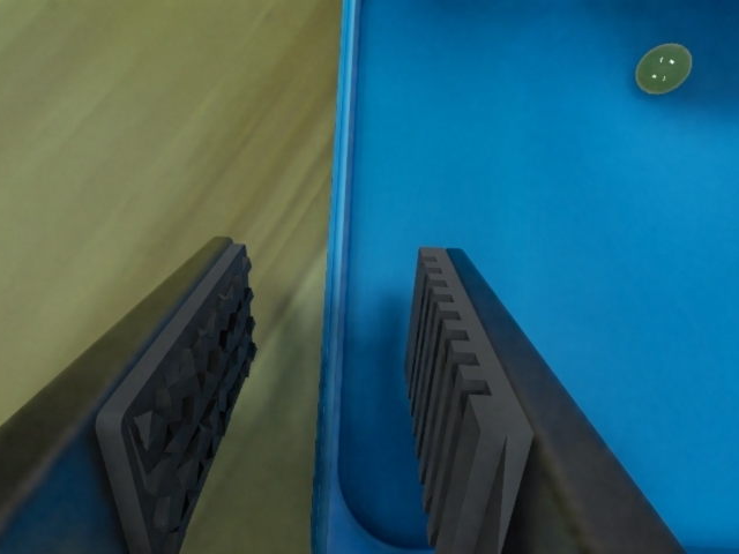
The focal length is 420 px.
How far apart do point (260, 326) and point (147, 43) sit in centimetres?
10.8

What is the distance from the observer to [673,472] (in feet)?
0.375

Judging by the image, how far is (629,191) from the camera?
0.135m

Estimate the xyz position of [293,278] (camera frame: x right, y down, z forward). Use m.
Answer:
(-0.023, 0.001, 0.124)

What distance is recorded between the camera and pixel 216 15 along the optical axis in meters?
0.145

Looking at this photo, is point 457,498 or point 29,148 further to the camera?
point 29,148

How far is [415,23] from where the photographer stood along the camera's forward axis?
0.146 meters

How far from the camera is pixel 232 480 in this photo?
0.358 ft

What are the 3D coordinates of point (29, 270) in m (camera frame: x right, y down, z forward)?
(-0.101, -0.002, 0.120)

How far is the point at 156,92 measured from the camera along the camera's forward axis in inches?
5.37

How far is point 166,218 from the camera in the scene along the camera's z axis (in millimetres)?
126

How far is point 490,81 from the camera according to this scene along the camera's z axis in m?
0.142

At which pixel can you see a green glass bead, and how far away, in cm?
[661, 74], 13.2 cm

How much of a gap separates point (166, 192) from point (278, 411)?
7.6cm

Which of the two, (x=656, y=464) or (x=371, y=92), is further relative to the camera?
(x=371, y=92)

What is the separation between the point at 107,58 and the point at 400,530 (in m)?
0.173

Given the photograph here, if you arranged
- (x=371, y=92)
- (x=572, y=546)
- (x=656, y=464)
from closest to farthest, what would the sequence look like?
1. (x=572, y=546)
2. (x=656, y=464)
3. (x=371, y=92)

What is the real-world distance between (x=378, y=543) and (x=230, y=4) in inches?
6.98
